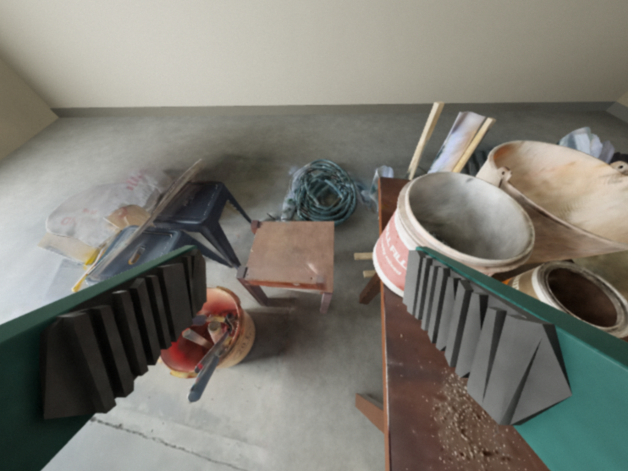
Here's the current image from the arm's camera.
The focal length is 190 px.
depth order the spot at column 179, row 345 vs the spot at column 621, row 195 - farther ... spot at column 179, row 345
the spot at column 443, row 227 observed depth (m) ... 0.433
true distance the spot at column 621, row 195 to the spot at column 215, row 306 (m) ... 1.323
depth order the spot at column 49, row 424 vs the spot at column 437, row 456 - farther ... spot at column 437, row 456
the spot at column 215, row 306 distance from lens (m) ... 1.004
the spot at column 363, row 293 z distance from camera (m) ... 1.059
